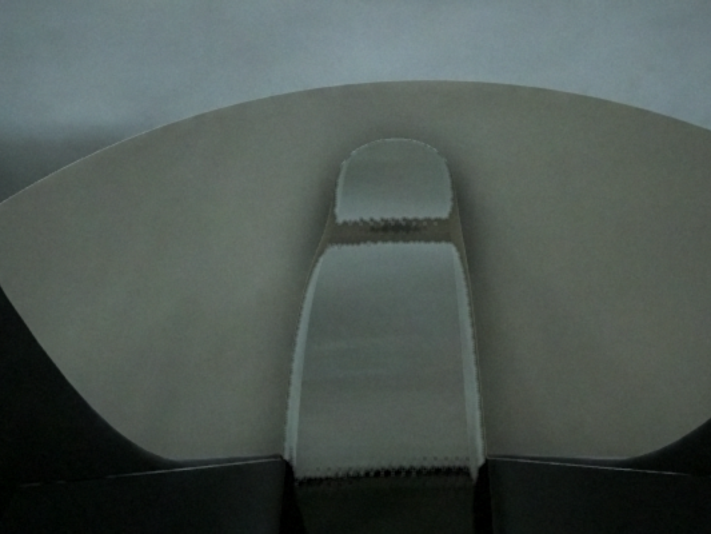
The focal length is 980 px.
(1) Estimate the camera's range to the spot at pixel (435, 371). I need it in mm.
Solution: 109 mm.
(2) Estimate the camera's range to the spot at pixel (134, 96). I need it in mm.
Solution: 335 mm.
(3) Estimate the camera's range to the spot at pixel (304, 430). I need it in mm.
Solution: 105 mm.
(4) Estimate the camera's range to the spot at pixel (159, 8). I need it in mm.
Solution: 310 mm.
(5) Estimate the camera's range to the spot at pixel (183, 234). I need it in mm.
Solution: 168 mm.
